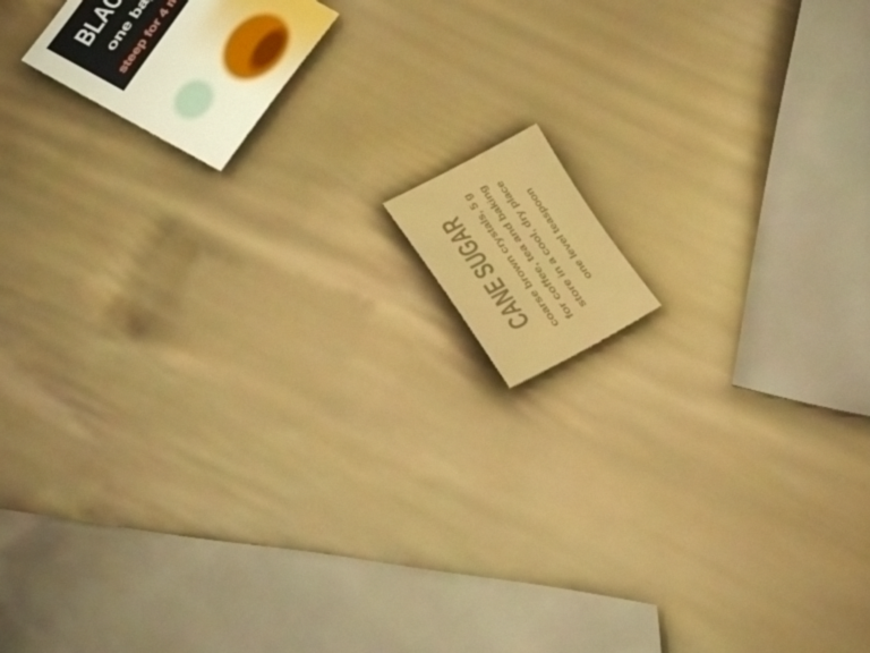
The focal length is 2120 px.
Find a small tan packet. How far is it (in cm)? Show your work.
Position in the image: (562, 280)
Opposite edges: (452, 302), (589, 208)
Size in the image = √((589 − 452)² + (302 − 208)²) = 166 px
Real size ≈ 4.3 cm
Distance from the camera = focal length × real size ÷ size in the image = 2120 × 4.3 ÷ 166 = 54.9 cm
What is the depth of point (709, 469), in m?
0.506
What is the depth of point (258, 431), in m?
0.518
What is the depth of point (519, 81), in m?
0.555
